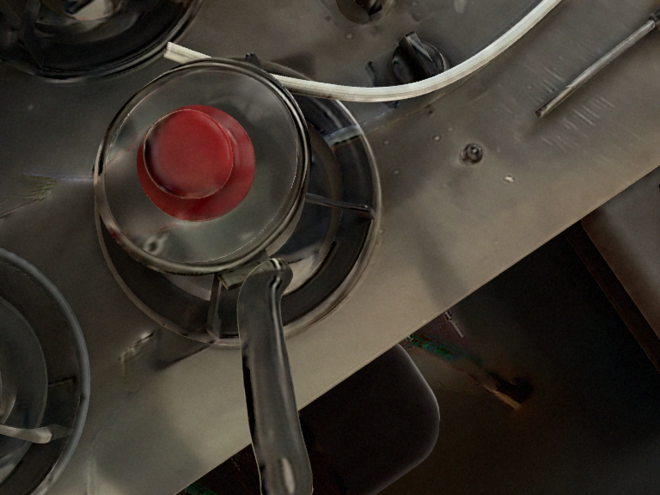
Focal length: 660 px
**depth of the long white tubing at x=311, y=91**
38.7 cm.

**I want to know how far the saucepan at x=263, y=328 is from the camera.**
31.7 cm.

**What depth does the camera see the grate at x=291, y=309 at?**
44.6 cm.

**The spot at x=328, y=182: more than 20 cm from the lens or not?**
Yep.

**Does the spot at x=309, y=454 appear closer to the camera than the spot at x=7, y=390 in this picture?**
Nope.

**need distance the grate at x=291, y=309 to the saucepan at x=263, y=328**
12.9 cm.

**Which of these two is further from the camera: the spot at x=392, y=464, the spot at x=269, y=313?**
The spot at x=392, y=464.

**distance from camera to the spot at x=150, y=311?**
44.6 cm.

